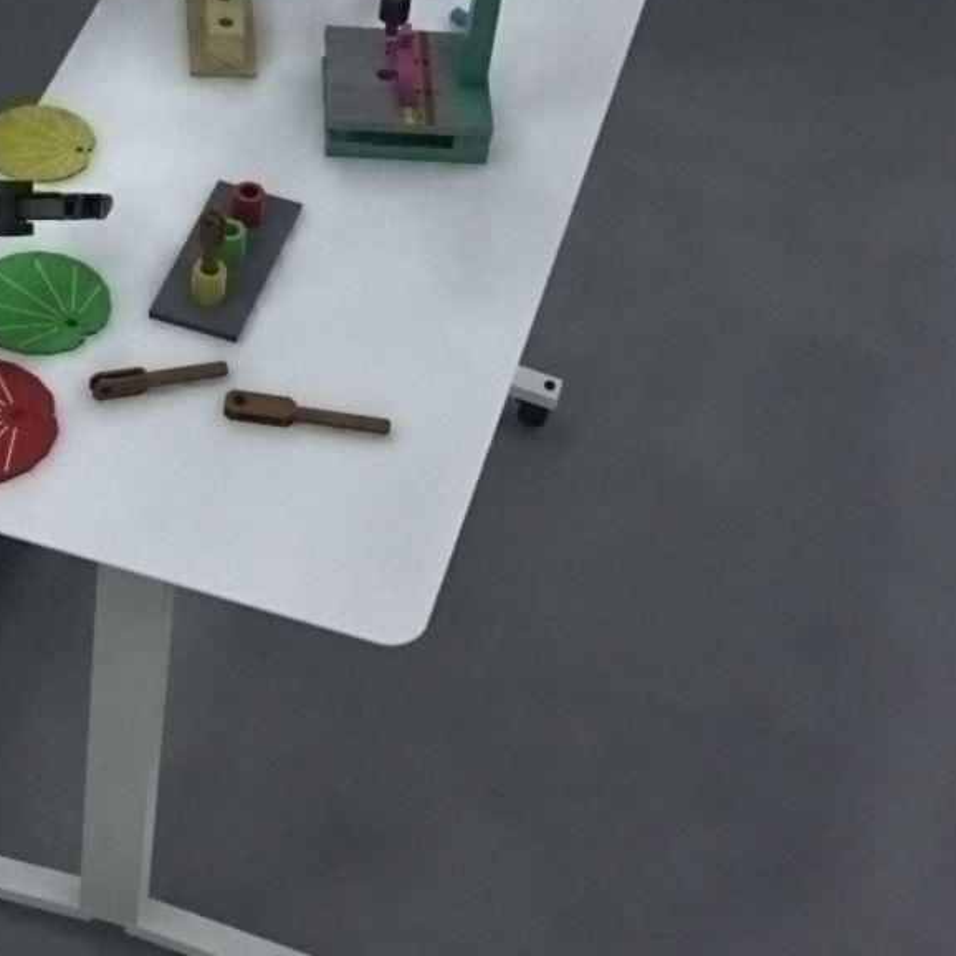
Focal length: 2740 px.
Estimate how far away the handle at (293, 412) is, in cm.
272.4
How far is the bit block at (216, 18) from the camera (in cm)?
324.6
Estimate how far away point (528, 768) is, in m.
3.439
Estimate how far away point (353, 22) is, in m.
3.207
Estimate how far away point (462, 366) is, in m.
2.819
